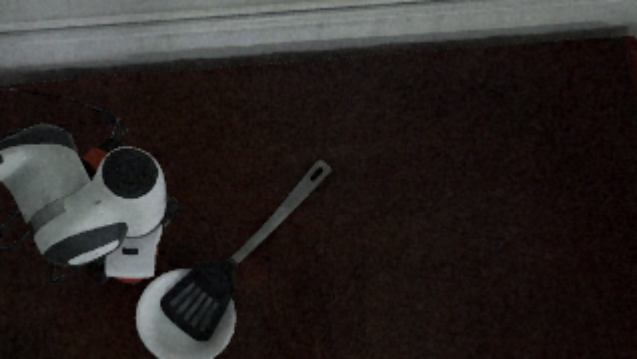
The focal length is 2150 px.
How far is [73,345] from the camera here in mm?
2986

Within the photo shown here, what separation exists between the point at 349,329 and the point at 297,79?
0.381 metres

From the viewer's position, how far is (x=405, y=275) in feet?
10.026

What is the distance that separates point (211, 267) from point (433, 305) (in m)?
0.323

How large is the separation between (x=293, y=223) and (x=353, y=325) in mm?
171

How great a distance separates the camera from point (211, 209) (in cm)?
306.4

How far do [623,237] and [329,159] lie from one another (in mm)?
437

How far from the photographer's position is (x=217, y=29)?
9.888ft

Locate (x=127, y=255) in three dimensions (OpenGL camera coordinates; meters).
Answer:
(-0.245, -0.098, -2.757)

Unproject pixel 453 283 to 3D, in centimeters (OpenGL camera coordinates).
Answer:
(19.2, -14.8, -305.8)

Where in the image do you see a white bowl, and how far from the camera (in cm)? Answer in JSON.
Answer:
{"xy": [175, 345], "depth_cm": 299.3}

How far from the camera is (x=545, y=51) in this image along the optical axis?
3.182m

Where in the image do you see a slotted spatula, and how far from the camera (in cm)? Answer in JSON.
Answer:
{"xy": [221, 289], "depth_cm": 297.7}

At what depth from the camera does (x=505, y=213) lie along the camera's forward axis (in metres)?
3.097

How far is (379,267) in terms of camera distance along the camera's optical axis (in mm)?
3057

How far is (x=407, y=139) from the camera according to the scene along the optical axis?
3.121m
